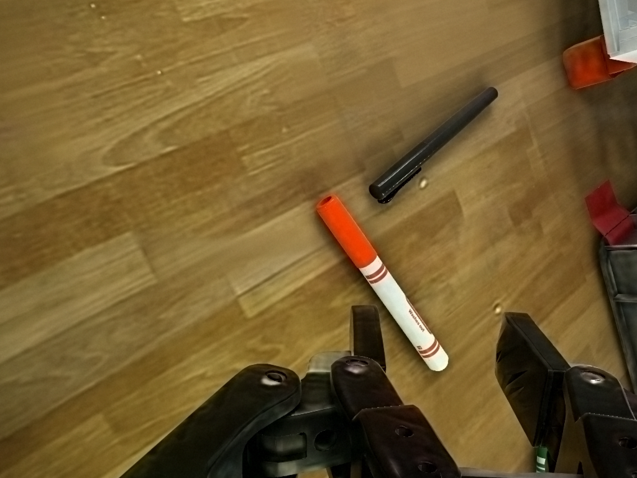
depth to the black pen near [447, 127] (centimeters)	36
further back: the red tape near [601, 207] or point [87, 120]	red tape near [601, 207]
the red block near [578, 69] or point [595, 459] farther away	red block near [578, 69]
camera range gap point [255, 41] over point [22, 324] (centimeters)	6
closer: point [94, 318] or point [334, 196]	point [94, 318]
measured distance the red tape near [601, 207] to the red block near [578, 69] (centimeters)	12
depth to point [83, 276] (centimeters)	25
